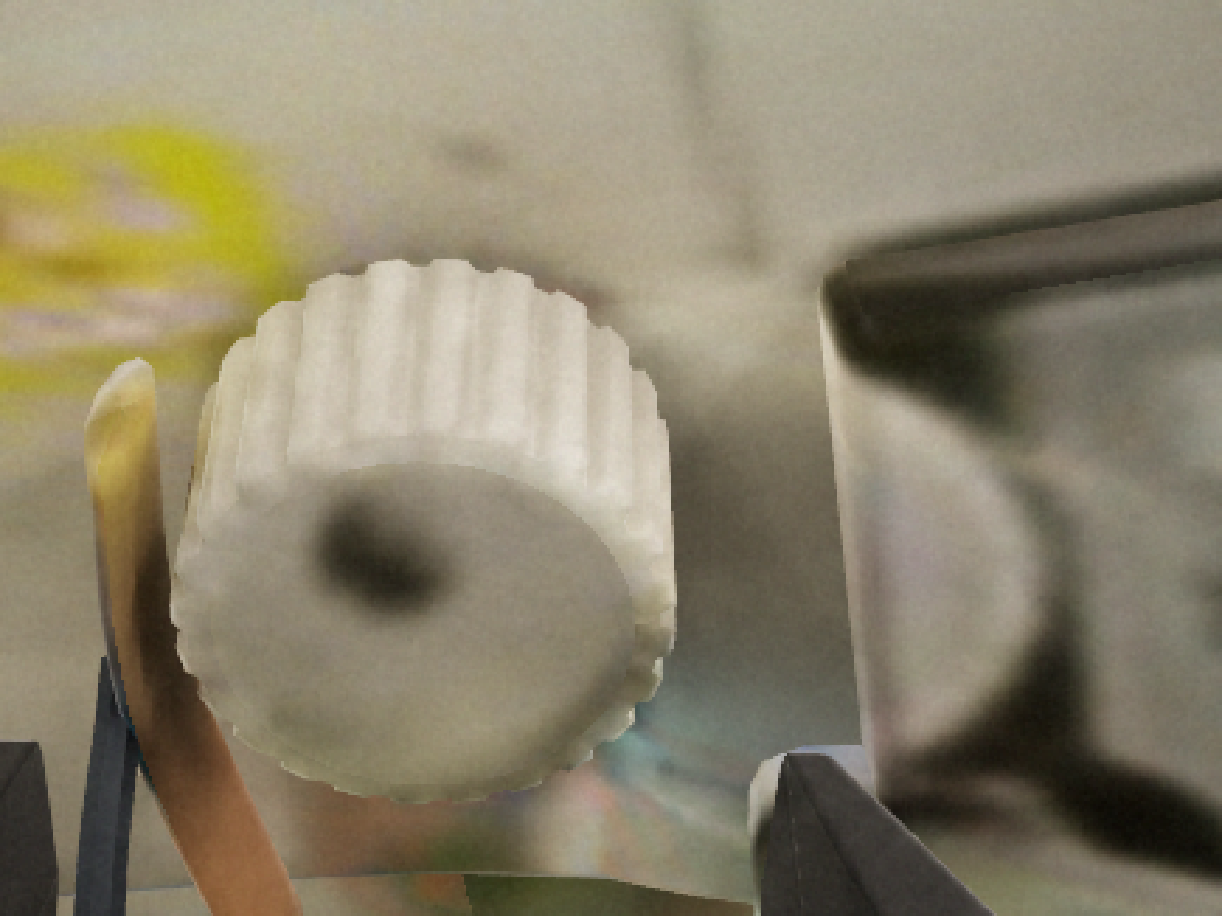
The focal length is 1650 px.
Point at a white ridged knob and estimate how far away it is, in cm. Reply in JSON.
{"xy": [358, 462], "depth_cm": 11.8}
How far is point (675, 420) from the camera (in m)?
0.15
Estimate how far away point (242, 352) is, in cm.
13.8
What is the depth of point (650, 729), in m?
0.17
